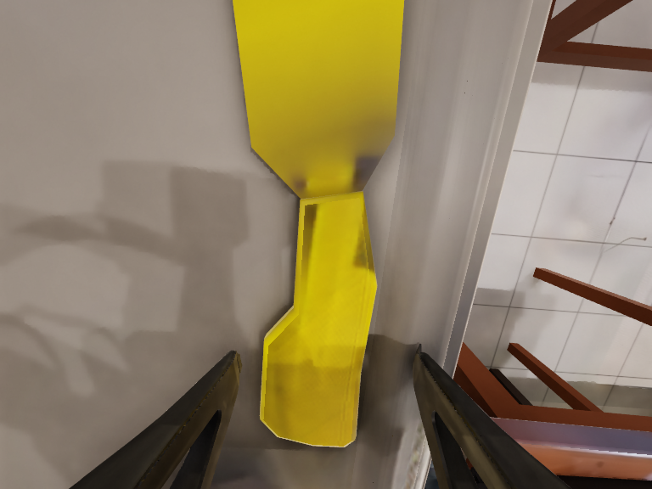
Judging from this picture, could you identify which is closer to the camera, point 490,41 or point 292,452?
point 490,41

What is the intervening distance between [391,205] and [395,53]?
0.051 m

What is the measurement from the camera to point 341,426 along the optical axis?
4.17 inches

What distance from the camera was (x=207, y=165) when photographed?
88 mm

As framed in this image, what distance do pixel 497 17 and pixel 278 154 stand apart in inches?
3.22

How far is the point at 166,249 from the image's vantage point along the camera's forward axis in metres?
0.096

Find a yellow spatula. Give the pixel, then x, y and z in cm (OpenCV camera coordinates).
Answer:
[337, 79], at (0.4, -5.7, 7.7)

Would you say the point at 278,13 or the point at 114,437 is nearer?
the point at 278,13

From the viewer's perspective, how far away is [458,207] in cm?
8.3

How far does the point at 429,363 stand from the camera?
85 millimetres

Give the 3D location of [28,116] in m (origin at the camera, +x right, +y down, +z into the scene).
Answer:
(-0.113, -0.049, 0.084)

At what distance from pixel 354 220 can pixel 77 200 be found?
0.114m

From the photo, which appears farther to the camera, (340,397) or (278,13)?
(340,397)

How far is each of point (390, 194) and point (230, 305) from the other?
0.284ft

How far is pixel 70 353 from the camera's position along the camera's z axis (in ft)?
0.359

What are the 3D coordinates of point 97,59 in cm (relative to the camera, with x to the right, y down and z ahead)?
(-8.2, -6.6, 8.0)

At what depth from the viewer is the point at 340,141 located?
0.267 feet

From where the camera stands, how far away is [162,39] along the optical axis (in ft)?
0.256
